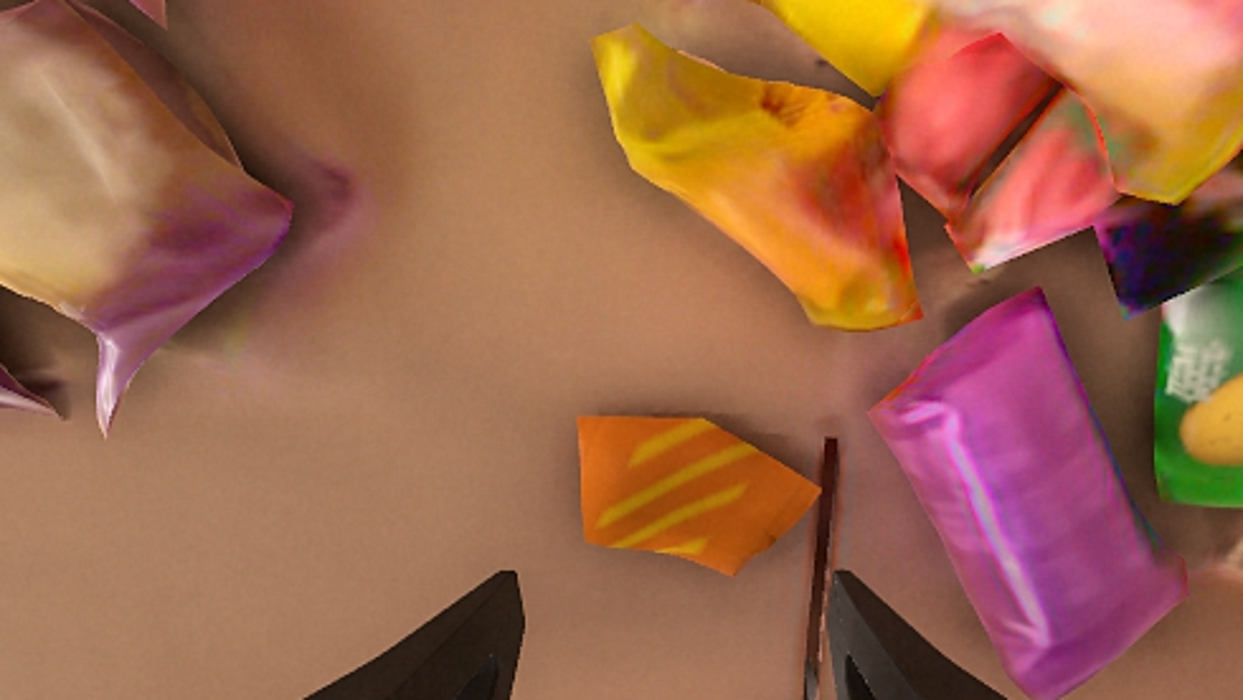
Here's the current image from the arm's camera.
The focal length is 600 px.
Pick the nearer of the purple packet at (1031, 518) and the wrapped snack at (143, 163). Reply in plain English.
That would be the wrapped snack.

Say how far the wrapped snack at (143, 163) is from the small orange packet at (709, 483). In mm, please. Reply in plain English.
My estimate is 106 mm.

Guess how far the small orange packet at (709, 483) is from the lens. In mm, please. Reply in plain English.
Maybe 126 mm.

